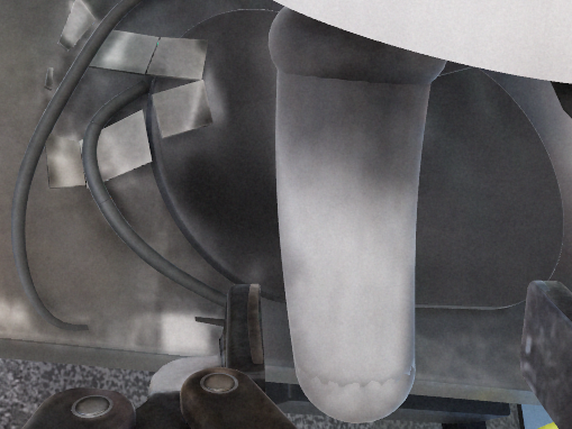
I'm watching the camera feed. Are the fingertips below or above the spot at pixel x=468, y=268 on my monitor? below
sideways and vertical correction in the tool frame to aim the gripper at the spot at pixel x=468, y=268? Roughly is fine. 5cm right, then 4cm down
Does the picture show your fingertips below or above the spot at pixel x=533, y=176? below
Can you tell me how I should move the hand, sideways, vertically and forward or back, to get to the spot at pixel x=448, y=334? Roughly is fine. 4cm right, then 6cm down, then 10cm forward
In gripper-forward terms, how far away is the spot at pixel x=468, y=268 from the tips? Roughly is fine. 11cm
